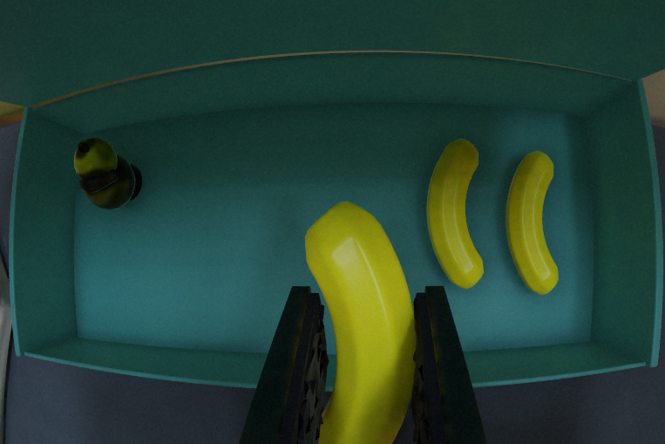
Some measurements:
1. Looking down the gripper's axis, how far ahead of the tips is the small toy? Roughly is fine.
For the fingertips to be even with the small toy, the arm must advance 8 centimeters.
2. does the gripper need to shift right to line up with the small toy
no
